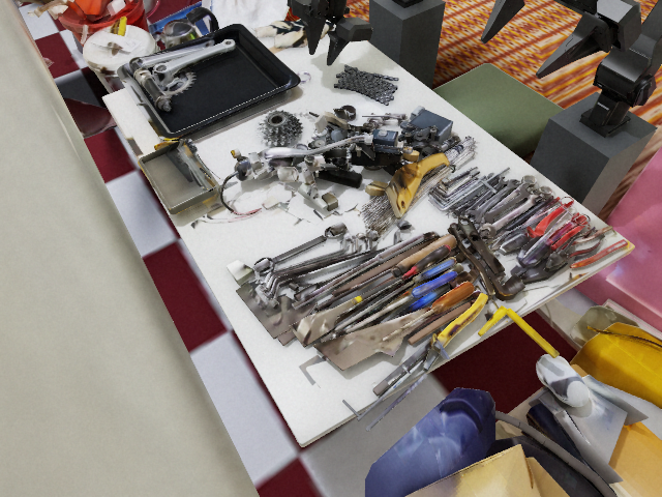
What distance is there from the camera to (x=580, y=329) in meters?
0.945

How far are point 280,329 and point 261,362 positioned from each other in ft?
0.176

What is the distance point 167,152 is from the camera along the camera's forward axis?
0.834 m

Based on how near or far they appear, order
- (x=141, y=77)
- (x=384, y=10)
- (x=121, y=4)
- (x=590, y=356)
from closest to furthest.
(x=590, y=356)
(x=141, y=77)
(x=384, y=10)
(x=121, y=4)

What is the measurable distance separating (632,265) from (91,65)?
4.970ft

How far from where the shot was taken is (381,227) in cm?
74.6

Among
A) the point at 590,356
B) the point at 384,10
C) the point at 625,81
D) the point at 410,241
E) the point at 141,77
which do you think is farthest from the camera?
the point at 384,10

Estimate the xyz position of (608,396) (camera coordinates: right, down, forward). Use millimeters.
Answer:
(398, 211, 650)

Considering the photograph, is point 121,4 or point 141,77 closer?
point 141,77

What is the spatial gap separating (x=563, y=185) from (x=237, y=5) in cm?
117.7

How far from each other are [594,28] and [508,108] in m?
0.820

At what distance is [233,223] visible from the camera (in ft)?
2.548

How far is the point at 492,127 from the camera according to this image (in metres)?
1.213

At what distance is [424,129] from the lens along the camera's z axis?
81.8 cm

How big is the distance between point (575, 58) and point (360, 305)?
16.23 inches

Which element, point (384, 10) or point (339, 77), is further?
point (384, 10)

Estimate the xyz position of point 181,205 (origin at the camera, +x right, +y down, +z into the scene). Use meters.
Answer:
(-0.247, -0.071, 0.749)

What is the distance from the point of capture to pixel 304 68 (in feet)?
3.357

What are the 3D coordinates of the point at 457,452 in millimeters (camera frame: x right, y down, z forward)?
(166, 268, 595)

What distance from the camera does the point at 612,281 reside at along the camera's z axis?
93.7cm

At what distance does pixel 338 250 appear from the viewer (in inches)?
28.41

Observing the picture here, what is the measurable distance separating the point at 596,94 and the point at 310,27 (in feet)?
1.960
